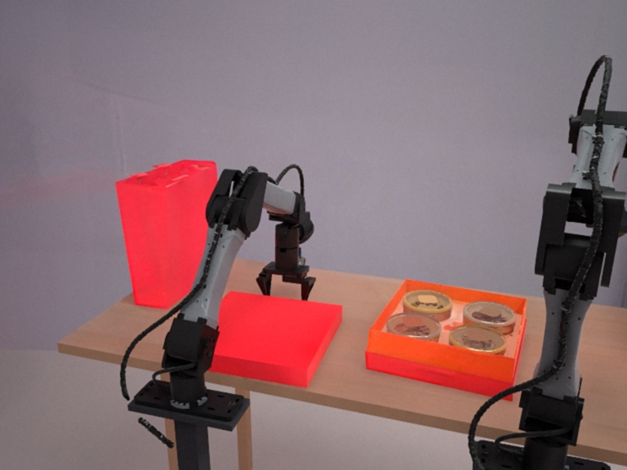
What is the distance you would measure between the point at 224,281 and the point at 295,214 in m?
0.30

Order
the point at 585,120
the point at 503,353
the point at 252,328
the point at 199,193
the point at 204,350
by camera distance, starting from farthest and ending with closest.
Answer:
the point at 199,193
the point at 252,328
the point at 503,353
the point at 204,350
the point at 585,120

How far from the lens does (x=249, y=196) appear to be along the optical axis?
1.12 meters

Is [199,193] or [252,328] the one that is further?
[199,193]

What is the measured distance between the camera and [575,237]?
2.462 feet

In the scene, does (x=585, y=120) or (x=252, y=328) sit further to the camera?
(x=252, y=328)

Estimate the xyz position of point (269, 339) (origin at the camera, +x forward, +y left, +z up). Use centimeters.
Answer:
(122.7, 9.2, -22.0)

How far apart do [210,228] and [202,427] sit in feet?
1.24

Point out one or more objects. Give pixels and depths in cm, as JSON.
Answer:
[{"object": "round container", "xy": [433, 306], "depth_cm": 129.0}]

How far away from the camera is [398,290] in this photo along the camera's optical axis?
1.35 metres

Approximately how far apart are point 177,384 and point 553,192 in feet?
2.31

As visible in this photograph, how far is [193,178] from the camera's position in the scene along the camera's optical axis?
1.49m

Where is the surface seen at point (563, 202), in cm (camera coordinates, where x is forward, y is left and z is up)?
(73.0, -31.5, 4.1)

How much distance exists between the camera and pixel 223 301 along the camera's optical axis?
1399 mm

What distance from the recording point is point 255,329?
1267 millimetres

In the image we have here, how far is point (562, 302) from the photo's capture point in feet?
2.57

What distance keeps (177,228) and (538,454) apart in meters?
0.95

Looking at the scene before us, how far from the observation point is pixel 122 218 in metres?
1.40
